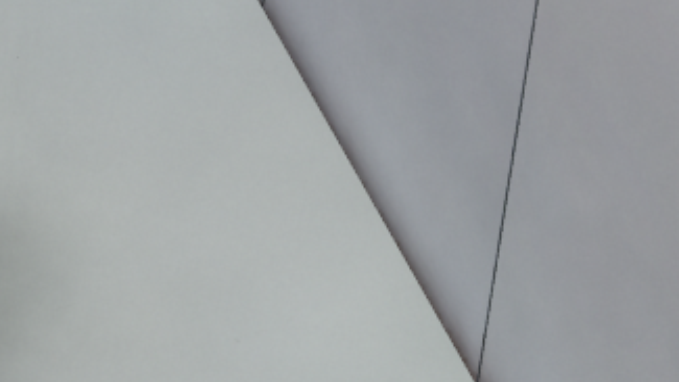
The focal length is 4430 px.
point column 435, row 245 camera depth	3.40 m
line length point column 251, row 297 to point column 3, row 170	0.23 m
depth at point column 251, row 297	3.43 m
